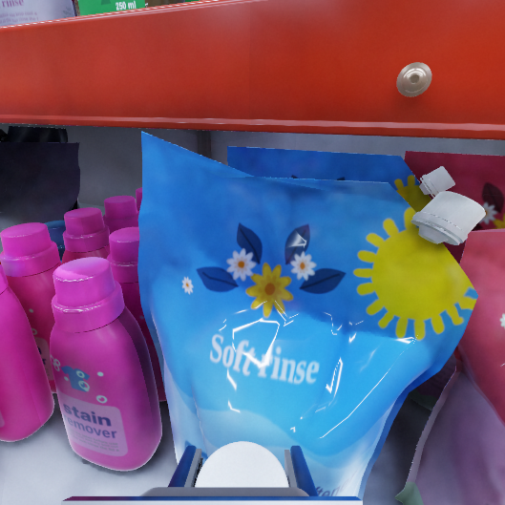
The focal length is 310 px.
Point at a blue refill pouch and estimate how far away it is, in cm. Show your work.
Location: (372, 311)
Edges: (140, 296), (450, 356)
Span in pixels = √((450 − 140)² + (356 − 296)²) = 316 px
Actual span ≈ 17.4 cm
Distance from the camera = focal length × actual span / span in pixels = 310 × 17.4 / 316 = 17.1 cm
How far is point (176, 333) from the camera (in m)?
0.183
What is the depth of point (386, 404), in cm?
14.6
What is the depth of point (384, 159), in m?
0.269
